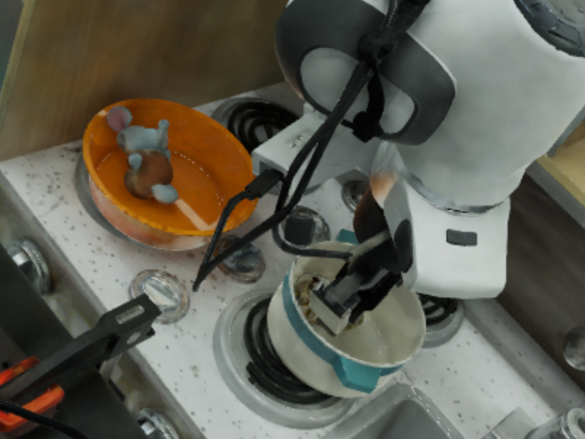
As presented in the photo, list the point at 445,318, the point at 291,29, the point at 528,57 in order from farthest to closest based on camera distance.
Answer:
1. the point at 445,318
2. the point at 291,29
3. the point at 528,57

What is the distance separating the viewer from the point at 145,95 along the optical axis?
0.842 m

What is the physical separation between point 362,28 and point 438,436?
1.407 feet

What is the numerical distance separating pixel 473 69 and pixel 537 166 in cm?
35.9

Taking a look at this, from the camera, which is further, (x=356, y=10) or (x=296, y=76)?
(x=296, y=76)

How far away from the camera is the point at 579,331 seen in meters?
0.803

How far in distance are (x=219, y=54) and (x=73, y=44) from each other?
19.7 centimetres

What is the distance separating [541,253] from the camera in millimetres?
872

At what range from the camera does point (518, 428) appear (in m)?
0.794

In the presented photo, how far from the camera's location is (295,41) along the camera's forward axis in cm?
50.2

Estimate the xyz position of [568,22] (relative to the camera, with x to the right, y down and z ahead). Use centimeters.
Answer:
(14.3, -10.2, 46.8)

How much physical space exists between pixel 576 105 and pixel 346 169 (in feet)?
0.544

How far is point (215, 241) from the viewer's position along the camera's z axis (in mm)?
548

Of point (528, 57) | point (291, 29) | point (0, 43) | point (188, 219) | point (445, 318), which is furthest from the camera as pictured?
point (445, 318)

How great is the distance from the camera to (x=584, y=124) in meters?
0.662

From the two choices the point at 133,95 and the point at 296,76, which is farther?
the point at 133,95

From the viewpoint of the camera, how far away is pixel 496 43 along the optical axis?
46.9 cm

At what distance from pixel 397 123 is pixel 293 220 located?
9.1cm

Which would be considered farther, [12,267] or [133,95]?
[133,95]

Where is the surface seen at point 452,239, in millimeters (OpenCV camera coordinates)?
(99, 13, 554)

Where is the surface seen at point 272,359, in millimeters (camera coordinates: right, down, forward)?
(-17, 114, 727)

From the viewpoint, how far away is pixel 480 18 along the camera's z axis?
471mm

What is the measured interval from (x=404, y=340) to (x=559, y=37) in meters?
0.358
